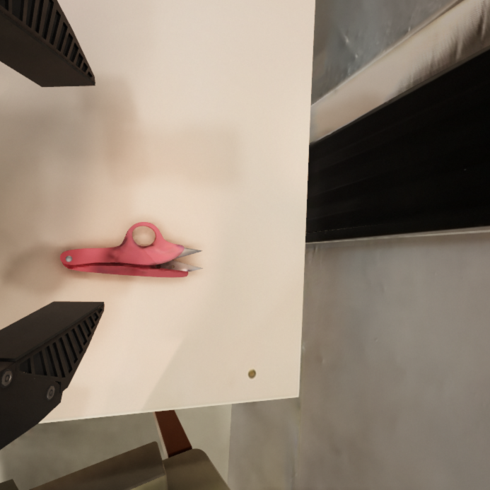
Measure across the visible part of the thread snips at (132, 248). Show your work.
Physical size ≈ 4.2 cm
Edges: (131, 275), (134, 224)
Apparent size = √((134 - 131)² + (275 - 224)²) = 51 px
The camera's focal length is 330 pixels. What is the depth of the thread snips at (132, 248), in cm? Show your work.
Distance = focal length · physical size / apparent size = 330 · 4.2 / 51 = 27.2 cm
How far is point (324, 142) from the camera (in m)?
0.702
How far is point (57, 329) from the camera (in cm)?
13.7
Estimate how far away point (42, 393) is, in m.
0.124
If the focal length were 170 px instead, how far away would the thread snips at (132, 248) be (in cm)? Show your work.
Distance = focal length · physical size / apparent size = 170 · 4.2 / 51 = 14.0 cm
